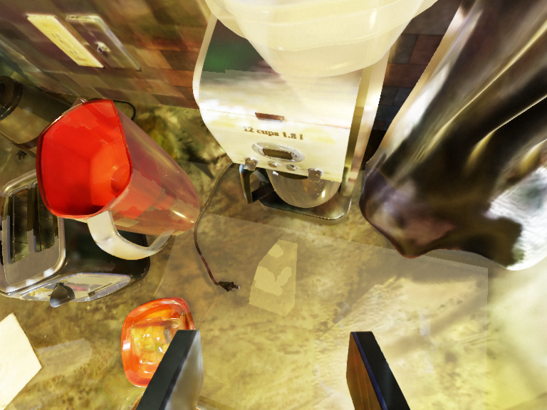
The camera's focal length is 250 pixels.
Estimate depth: the paper napkin @ (x=1, y=371).
(A) 39.6 inches
(B) 22.5 inches
(C) 12.8 inches
(B) 22.5 inches
Distance of the spot at pixel (x=177, y=364) relative to the red pitcher @ (x=151, y=196)?
(A) 9.3 inches
(B) 15.3 inches
(B) 15.3 inches
From the camera's point of view, is the spot at pixel (x=177, y=364) more than 4 inches away?
(A) Yes
(B) No
(B) No
Where along the depth axis is the red pitcher @ (x=151, y=196), counting from the camera?
(A) 59.6 inches
(B) 114.1 inches
(C) 16.2 inches
(D) 31.1 inches
(C) 16.2 inches
Farther one, the spot at pixel (x=48, y=55) or the spot at pixel (x=85, y=150)?
(A) the spot at pixel (x=85, y=150)
(B) the spot at pixel (x=48, y=55)
(B) the spot at pixel (x=48, y=55)
For the log: distance between the spot at pixel (x=183, y=332) and the paper napkin @ (x=1, y=371)?
(A) 16.8 inches
(B) 32.2 inches
(B) 32.2 inches
